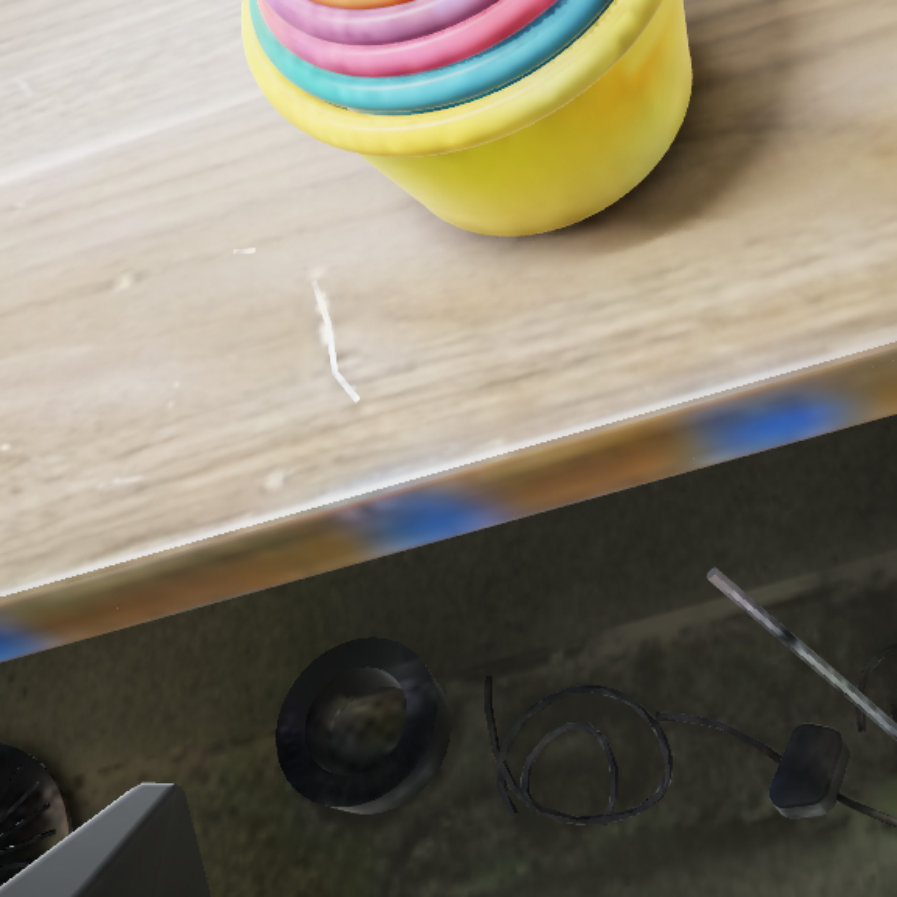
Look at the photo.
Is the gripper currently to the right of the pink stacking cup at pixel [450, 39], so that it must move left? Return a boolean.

True

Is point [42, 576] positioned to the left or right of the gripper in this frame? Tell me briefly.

Left, no doubt.

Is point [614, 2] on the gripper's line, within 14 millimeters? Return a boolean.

False

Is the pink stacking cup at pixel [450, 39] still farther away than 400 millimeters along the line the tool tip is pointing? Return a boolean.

False

